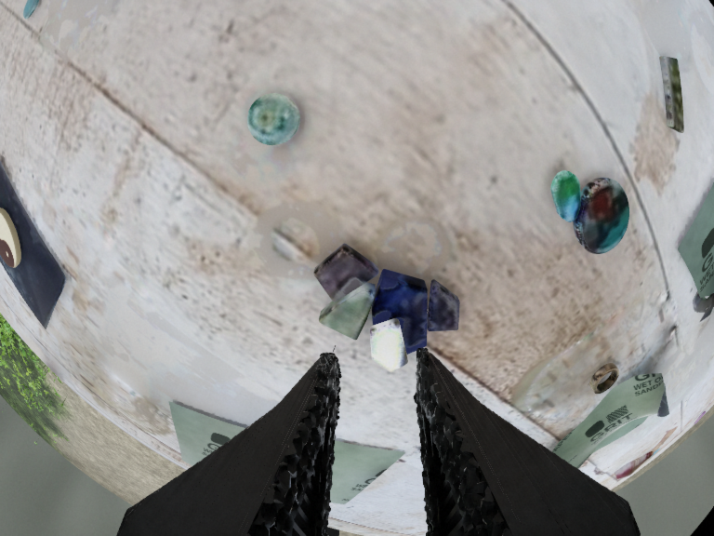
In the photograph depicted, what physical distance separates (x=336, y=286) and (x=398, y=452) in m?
0.122

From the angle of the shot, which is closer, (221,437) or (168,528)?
(168,528)

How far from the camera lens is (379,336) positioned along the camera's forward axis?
0.341ft

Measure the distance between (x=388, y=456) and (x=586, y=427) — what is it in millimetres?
142

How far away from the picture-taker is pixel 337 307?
10.4 centimetres

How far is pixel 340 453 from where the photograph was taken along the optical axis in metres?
0.161

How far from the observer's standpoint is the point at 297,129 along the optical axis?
0.086 metres

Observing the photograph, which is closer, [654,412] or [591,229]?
[591,229]

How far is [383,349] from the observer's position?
107mm

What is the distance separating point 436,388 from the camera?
0.067 m

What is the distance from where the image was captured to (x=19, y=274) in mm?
116

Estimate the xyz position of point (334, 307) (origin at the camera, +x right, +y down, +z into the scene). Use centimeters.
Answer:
(-0.8, 1.4, 10.6)

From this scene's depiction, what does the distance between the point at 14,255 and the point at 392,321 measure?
0.733 ft

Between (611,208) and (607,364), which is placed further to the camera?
(607,364)

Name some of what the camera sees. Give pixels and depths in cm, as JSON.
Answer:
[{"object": "dark multicolour oval stone", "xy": [604, 212], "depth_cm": 8.6}, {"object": "grey green stone", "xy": [343, 310], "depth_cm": 10.5}, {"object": "small green round stone", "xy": [277, 120], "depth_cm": 8.2}, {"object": "white stone", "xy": [383, 348], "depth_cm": 10.6}, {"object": "purple stone slab", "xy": [450, 305], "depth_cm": 10.5}, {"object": "curled green sandpaper", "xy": [635, 403], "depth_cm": 13.2}]

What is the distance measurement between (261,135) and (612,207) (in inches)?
4.90

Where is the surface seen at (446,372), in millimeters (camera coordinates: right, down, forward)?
(23, 27, 75)

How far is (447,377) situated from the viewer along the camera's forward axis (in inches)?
2.85
